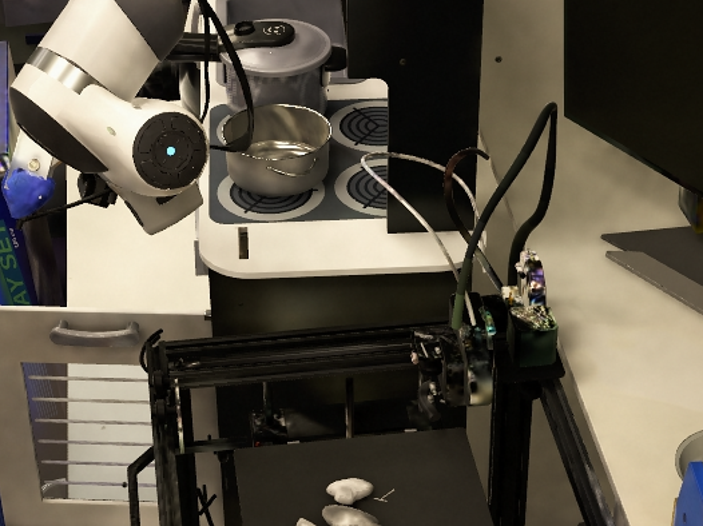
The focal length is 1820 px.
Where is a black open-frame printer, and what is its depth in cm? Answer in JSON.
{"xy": [271, 473], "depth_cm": 174.4}
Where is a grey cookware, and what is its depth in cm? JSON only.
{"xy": [253, 43], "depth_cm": 206.3}
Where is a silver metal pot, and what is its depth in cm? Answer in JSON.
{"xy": [278, 135], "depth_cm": 205.8}
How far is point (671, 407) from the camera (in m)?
1.75
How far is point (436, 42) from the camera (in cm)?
179.3
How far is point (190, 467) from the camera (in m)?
1.91
